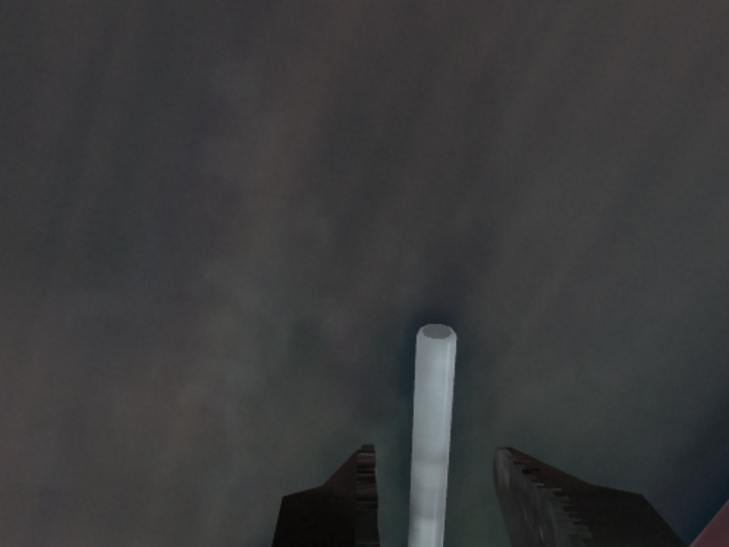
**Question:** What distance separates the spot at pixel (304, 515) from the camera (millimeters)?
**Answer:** It's roughly 91 mm from the lens.

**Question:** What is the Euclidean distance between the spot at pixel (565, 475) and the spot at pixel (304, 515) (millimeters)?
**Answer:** 39 mm

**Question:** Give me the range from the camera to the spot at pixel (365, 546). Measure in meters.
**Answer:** Roughly 0.083 m from the viewpoint.

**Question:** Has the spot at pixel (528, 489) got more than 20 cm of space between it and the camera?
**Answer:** No.

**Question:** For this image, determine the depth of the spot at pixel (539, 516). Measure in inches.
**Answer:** Roughly 3.9 in.

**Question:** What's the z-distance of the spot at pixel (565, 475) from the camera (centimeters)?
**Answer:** Around 10.7 cm.

